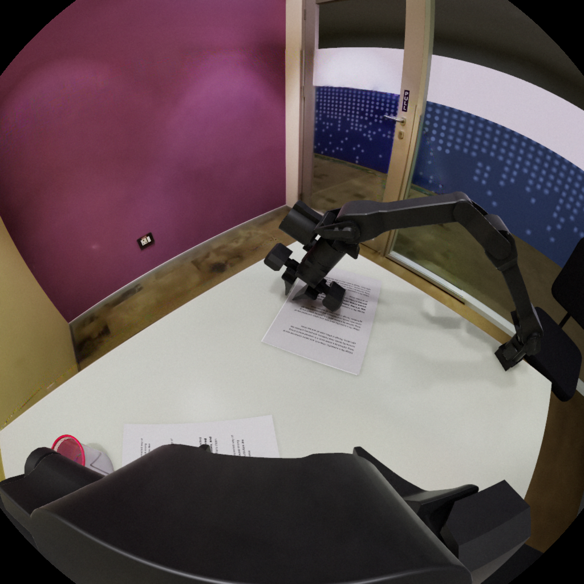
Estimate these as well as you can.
Prompt: What planar nudge makes the fingers point straight at the spot at pixel (451, 205) in centimeters? Round it.
Response: 24 centimetres right and 21 centimetres up to line up with the spot at pixel (451, 205).

Prompt: You're trying to reach the spot at pixel (404, 205). Move left or right?
Response: right

Prompt: With 10 centimetres more along my pointing direction, would I still be short of the spot at pixel (451, 205)? Answer yes or no.
Response: yes

Prompt: Along the tool's pointing axis, how far past the tip is the spot at pixel (404, 205) in centimeters? Round it.
Response: Around 24 centimetres forward.

Prompt: Checking: how far is the spot at pixel (290, 434) from my camera right now in centimeters? Round it.
Response: 38 centimetres.

